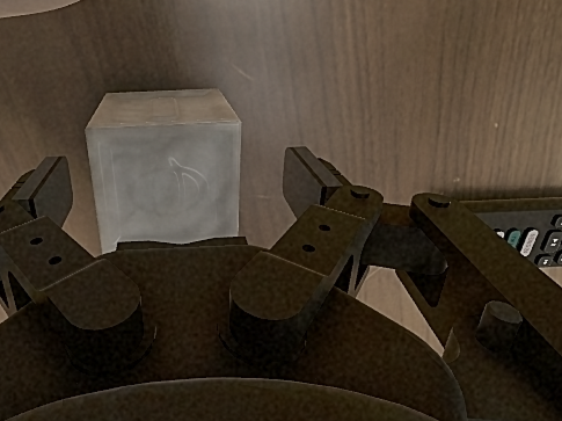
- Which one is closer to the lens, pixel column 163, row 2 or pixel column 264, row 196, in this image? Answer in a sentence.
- The closer one is pixel column 163, row 2.
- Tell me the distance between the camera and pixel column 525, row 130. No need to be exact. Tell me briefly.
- Around 23 centimeters.
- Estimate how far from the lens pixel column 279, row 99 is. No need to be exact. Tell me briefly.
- Looks like 18 centimeters.
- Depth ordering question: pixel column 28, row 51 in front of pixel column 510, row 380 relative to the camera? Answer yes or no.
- no
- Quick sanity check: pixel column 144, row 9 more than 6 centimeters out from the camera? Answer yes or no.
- yes
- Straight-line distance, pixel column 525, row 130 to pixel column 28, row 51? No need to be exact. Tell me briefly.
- Somewhere around 25 centimeters.
